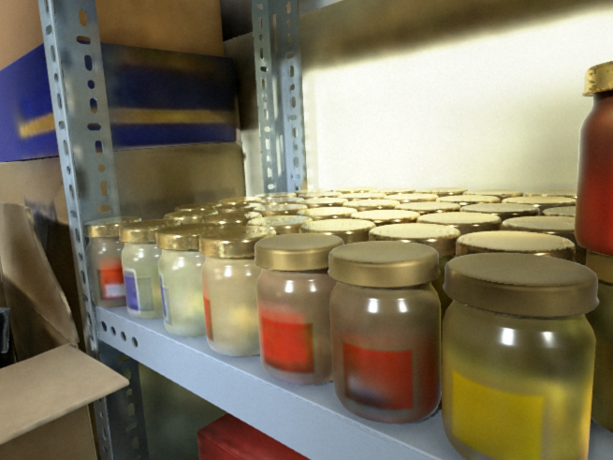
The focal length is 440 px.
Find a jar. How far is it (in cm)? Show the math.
Pixel: (384, 361)
Edge pixels: (331, 353), (440, 351)
Size in pixels = sqrt((440 - 331)**2 + (353 - 351)**2) = 109 px
Physical size ~ 4.9 cm
Depth = focal length * physical size / size in pixels = 440 * 4.9 / 109 = 19.8 cm
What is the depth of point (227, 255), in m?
0.260
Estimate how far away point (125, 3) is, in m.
0.566
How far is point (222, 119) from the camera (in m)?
0.660
